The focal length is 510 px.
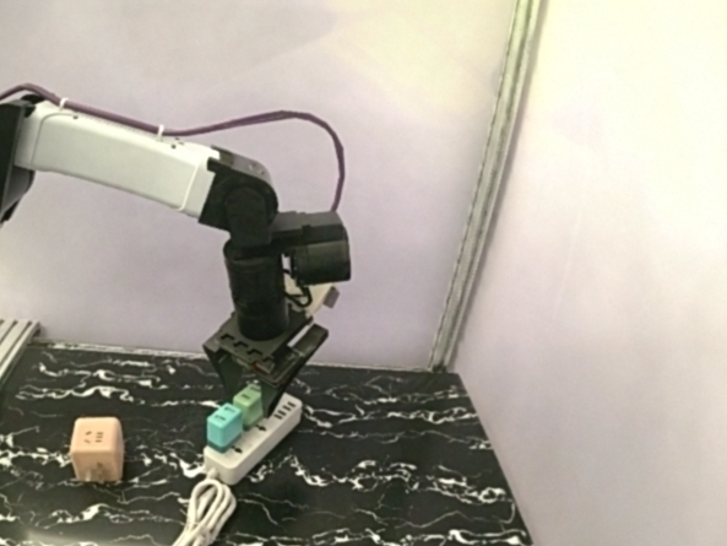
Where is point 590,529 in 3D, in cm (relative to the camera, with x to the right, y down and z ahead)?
(25.3, 26.7, 46.2)

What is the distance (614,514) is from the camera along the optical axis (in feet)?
1.42

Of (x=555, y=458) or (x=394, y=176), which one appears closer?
(x=555, y=458)

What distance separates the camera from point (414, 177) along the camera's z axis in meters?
0.77

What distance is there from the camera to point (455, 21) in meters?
0.67

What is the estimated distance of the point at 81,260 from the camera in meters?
0.74

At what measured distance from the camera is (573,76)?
1.920 feet

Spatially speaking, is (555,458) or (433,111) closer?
(555,458)

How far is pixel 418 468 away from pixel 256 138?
51.1cm

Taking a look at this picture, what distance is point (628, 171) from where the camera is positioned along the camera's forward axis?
1.586 feet

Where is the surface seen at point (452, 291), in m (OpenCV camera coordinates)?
(0.147, 0.029, 0.826)

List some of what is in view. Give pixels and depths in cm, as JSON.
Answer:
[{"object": "light blue block", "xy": [224, 420], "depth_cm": 54.0}, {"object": "white power strip", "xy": [265, 439], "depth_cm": 58.6}]

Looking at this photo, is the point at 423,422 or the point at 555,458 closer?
the point at 555,458

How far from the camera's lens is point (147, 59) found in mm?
629

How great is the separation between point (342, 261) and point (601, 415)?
0.32 metres

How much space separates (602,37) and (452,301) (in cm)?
47.5

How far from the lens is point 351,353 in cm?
89.6

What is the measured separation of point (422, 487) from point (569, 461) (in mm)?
189
